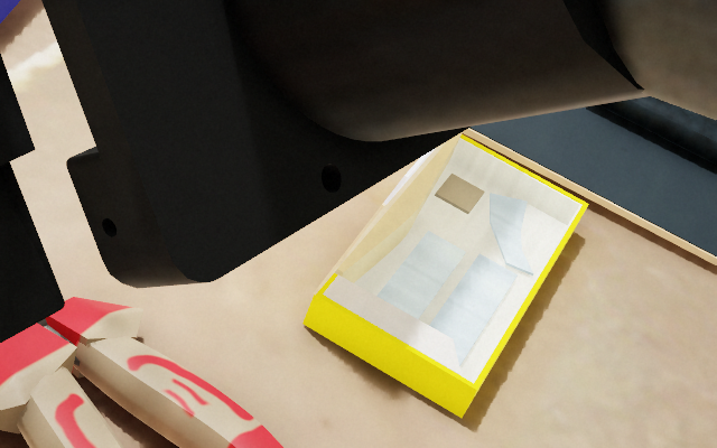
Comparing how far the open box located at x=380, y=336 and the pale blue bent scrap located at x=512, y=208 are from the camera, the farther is the pale blue bent scrap.
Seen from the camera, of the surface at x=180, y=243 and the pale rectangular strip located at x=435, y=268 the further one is the pale rectangular strip located at x=435, y=268.
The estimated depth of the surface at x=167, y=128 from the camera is 15 cm.
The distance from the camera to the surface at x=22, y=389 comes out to 31 cm.
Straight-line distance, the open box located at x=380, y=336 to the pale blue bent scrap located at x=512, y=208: 10 cm.
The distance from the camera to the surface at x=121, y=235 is 15 cm.
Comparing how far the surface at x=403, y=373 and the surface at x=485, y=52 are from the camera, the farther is the surface at x=403, y=373.
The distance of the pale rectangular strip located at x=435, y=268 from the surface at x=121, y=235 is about 26 cm.
